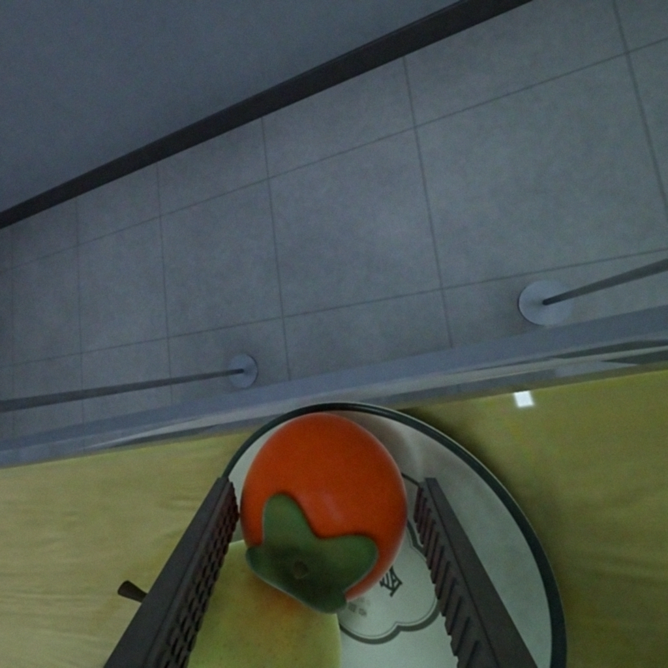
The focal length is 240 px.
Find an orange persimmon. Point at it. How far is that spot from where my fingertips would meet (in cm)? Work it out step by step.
Where the fingertips would meet: at (327, 477), depth ≈ 11.7 cm
Orange persimmon: at (297, 488), depth ≈ 8.5 cm
Forward = object depth - fingertip depth = 8.5 - 11.7 = -3.2 cm
Right of the fingertips ≈ -1.0 cm
Down from the fingertips ≈ -1.5 cm
Total distance = sqrt(forward^2 + right^2 + down^2) = sqrt((-3.2)^2 + (-1.0)^2 + (-1.5)^2) = 3.7 cm
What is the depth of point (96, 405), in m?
1.247
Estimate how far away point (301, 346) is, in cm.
95.5
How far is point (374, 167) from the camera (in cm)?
91.0
